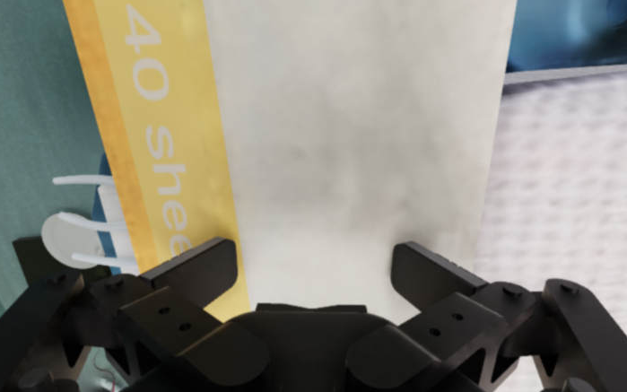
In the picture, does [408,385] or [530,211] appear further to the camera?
[530,211]

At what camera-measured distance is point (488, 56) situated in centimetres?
10.5

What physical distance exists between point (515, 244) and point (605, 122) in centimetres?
5.8

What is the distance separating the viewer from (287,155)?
12.0cm

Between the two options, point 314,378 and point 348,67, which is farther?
point 348,67

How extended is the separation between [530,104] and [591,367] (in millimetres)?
92

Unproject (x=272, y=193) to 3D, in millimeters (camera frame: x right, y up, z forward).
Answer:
(-16, 1, 125)

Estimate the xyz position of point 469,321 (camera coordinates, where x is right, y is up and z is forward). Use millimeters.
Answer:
(37, -29, 72)

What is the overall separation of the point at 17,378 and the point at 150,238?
7.3 centimetres

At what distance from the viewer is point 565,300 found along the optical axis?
8.8cm

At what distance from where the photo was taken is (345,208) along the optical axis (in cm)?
12.6

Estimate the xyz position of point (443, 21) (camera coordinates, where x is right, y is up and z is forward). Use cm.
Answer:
(4.2, 5.7, 10.2)

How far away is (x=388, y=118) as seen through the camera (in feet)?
0.37

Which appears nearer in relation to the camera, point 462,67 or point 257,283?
point 462,67

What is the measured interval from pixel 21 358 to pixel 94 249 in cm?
111.8

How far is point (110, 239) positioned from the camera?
146 millimetres

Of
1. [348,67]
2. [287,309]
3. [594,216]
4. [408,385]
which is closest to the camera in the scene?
[408,385]

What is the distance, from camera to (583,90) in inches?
4.66

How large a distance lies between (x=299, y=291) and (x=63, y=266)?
3.931 feet

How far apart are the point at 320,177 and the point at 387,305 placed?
0.223ft

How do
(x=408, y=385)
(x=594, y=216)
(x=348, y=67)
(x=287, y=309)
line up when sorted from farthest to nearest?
1. (x=594, y=216)
2. (x=348, y=67)
3. (x=287, y=309)
4. (x=408, y=385)

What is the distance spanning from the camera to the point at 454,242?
0.423 feet

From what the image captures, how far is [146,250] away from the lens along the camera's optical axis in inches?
5.38
